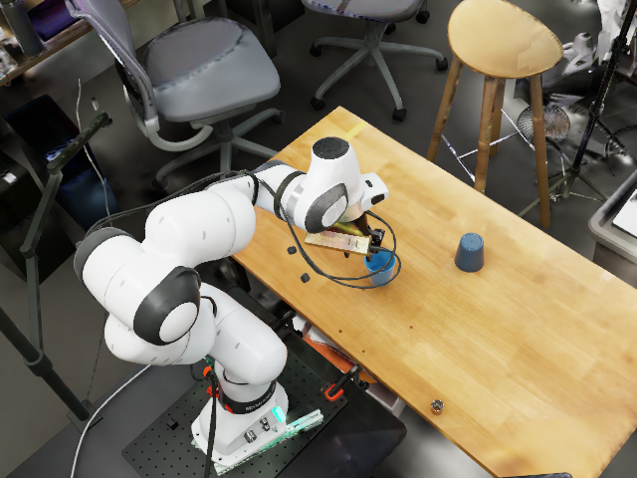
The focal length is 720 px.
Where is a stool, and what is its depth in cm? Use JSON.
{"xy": [530, 49], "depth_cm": 225.7}
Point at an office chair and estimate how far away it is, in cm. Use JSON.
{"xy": [350, 8], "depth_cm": 287.3}
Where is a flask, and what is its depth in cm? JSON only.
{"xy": [26, 29], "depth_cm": 251.6}
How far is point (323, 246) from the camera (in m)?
1.411
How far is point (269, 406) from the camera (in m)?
1.527
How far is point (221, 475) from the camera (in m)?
1.580
